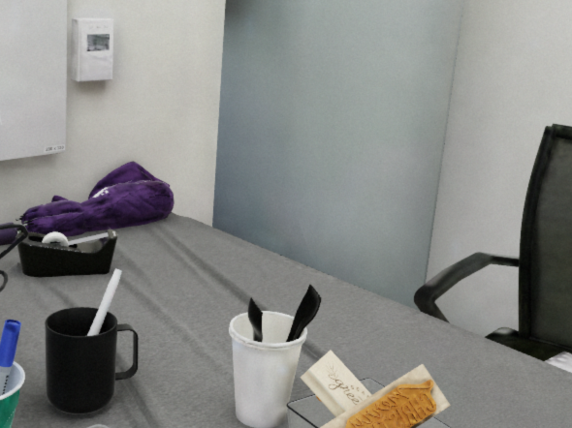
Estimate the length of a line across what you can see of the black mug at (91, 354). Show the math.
Actual size: about 12.3 cm
Endpoints: (91, 307), (91, 412)
Apparent size = 412 - 307 = 105 px
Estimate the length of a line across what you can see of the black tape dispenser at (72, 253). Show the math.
Actual size: about 15.0 cm
Endpoints: (19, 255), (114, 252)
Apparent size = sqrt((114 - 19)^2 + (255 - 252)^2) = 95 px
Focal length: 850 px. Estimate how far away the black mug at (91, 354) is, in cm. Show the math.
Depth = focal length * actual size / apparent size = 850 * 12.3 / 105 = 99.6 cm
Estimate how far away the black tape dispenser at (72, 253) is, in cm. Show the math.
Depth = focal length * actual size / apparent size = 850 * 15.0 / 95 = 134.2 cm
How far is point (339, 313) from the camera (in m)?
1.311
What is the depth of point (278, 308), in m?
1.312
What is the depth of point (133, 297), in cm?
131.6
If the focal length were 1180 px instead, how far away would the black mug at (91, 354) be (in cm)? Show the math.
Depth = focal length * actual size / apparent size = 1180 * 12.3 / 105 = 138.2 cm
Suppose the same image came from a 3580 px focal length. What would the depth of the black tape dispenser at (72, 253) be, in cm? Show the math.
Depth = focal length * actual size / apparent size = 3580 * 15.0 / 95 = 565.3 cm
